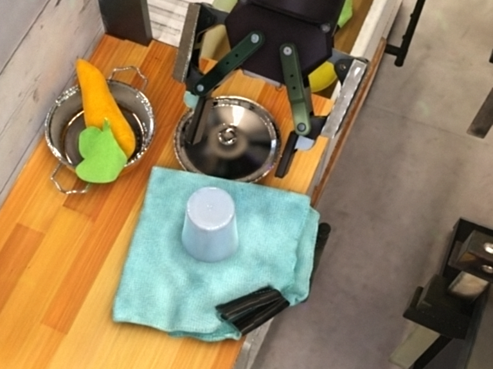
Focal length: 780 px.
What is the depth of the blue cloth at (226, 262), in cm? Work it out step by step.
Real span ≈ 15.5 cm
Edge pixels: (130, 245), (309, 278)
Span in pixels = √((309 − 130)² + (278 − 245)²) = 182 px
Distance = focal length × real span ÷ span in pixels = 780 × 15.5 ÷ 182 = 66.4 cm
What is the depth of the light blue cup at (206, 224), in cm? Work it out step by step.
Real span ≈ 4.3 cm
Edge pixels: (183, 224), (236, 224)
Span in pixels = 236 − 183 = 53 px
Distance = focal length × real span ÷ span in pixels = 780 × 4.3 ÷ 53 = 63.3 cm
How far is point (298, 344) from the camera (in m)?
1.22
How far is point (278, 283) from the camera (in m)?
0.64
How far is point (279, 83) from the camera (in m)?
0.58
